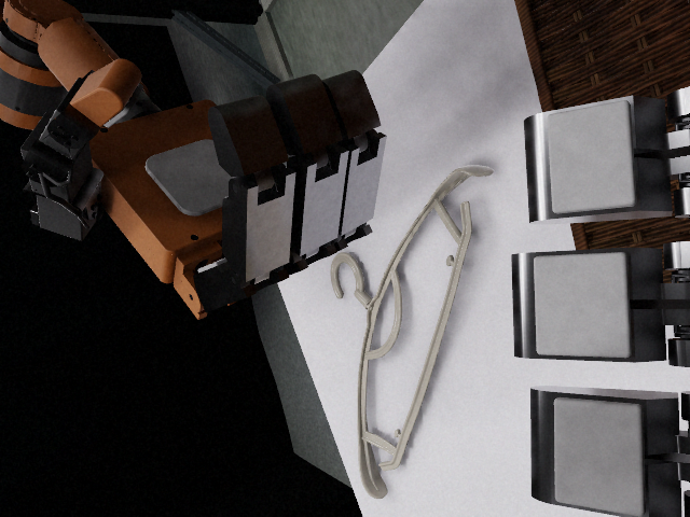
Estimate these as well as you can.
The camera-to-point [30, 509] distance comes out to 164.1 cm.
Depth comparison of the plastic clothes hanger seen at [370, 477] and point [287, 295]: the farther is point [287, 295].
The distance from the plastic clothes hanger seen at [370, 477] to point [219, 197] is 43.1 cm.
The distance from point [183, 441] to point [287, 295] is 131.4 cm.
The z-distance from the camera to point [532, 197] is 16.8 cm.
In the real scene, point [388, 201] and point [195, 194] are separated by 26.1 cm, point to point.
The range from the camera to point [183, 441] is 196.7 cm.
